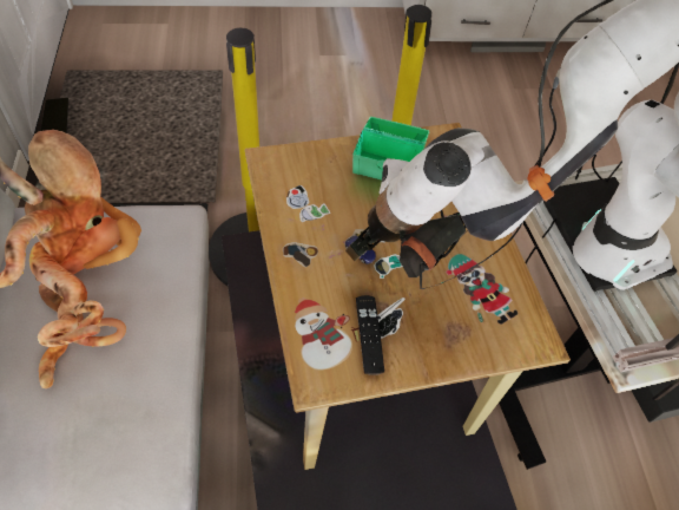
In the real scene, the black remote control at pixel column 371, row 319 and the point at column 388, row 505 are separated by 57 centimetres, point to point.
The black remote control at pixel column 371, row 319 has a depth from the camera of 111 centimetres.
The camera's distance to the point at column 68, row 215 is greater than its distance to the point at column 470, row 295 by 44 centimetres.
The straight-line distance between the point at column 564, row 263 and the point at column 409, row 470 is 62 centimetres.
The segment joining the point at column 587, row 248 and the point at column 87, row 283 has a length of 131 centimetres.
A straight line from the point at column 68, row 215 to the point at column 470, row 295 would be 109 centimetres long.
